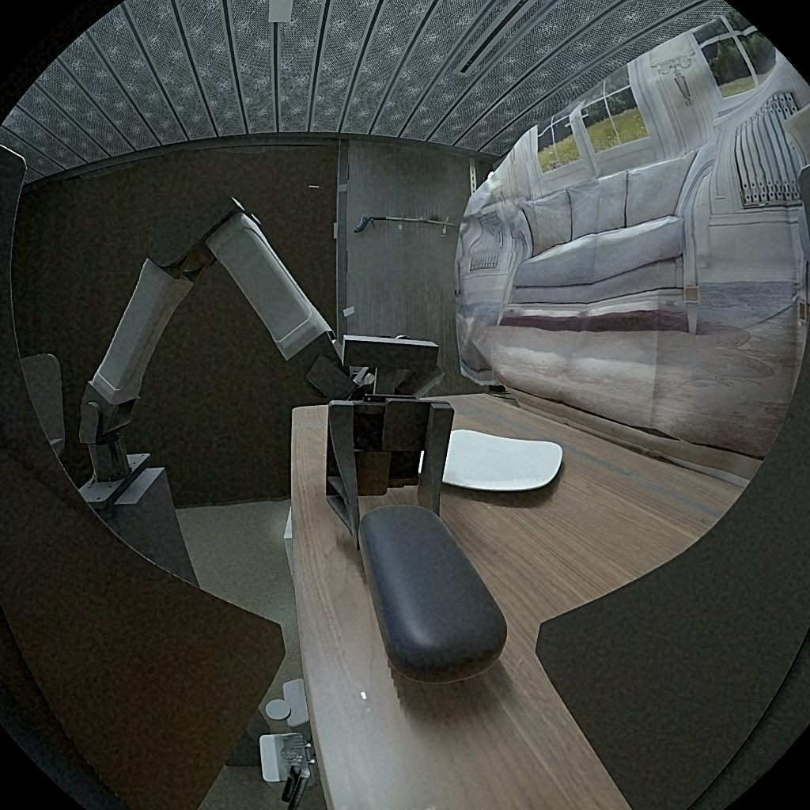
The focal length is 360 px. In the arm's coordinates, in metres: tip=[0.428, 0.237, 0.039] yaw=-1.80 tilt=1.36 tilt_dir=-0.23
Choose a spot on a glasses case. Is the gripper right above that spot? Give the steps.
Glasses case: pixel (405, 586)
Going straight down, the gripper lands at: (411, 774)
Gap right in the picture ~ -0.003 m
Gap up in the picture ~ 0.087 m
Picture right, in the arm's axes = (cos(yaw), sin(yaw)) = (cos(-1.80), sin(-1.80)) = (-0.227, -0.974)
Picture up, in the arm's axes = (-sin(yaw), cos(yaw)) = (0.974, -0.227)
Move = gap right * picture right + gap up * picture up = -0.003 * (-0.227, -0.974) + 0.087 * (0.974, -0.227) = (0.085, -0.017) m
New position = tip + move = (0.428, 0.237) + (0.085, -0.017) = (0.513, 0.220) m
Length of the move = sqrt(0.085**2 + (-0.017)**2) = 0.087 m
Lined up (within 0.02 m)? 0.087 >= 0.02, so no
